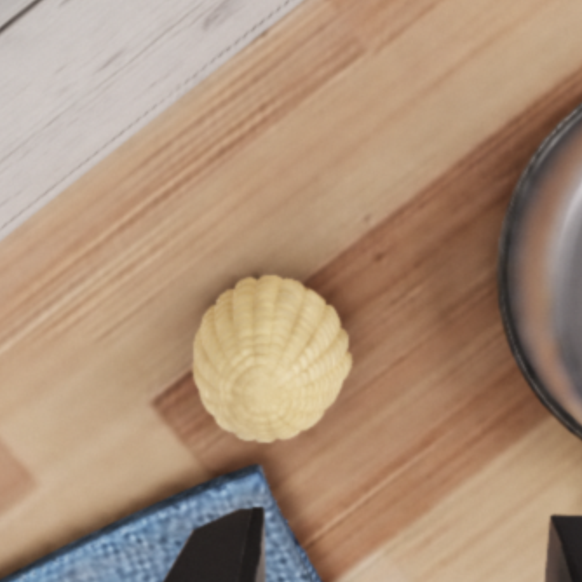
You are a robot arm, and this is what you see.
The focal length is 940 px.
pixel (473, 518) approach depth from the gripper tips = 6 cm
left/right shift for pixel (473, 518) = 2 cm right
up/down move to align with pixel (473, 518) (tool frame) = 3 cm down
